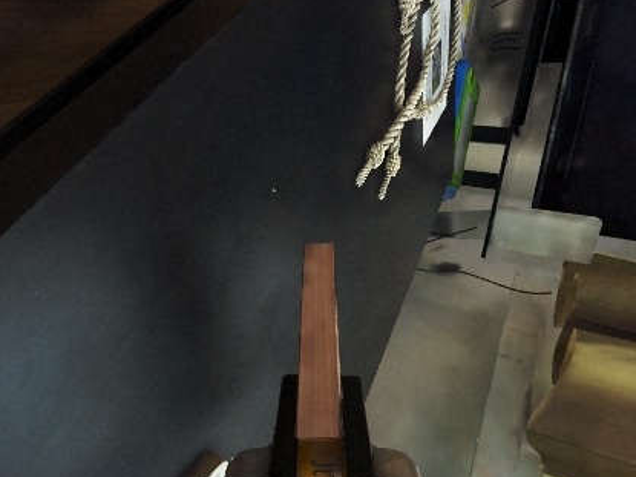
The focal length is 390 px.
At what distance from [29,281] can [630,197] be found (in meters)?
1.179

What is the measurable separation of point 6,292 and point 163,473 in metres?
0.153

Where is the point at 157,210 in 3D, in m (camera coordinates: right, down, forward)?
(-0.078, -0.013, 0.188)

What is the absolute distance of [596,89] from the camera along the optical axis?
951mm

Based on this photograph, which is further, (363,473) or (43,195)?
(43,195)

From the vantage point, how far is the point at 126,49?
39.2 cm

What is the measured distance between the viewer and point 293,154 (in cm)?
28.2

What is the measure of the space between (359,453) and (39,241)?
0.135 m

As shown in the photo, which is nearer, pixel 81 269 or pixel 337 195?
pixel 81 269

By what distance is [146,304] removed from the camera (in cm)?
19.4

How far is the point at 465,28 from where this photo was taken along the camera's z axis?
0.962 metres

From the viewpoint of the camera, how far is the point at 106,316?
0.175m

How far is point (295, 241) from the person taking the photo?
0.309 metres

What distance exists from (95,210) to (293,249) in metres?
0.167

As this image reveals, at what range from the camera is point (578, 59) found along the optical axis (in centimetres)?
95.8

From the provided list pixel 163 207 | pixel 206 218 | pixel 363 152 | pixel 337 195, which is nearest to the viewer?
pixel 163 207

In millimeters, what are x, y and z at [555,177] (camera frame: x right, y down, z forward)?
(619, -160, 1005)
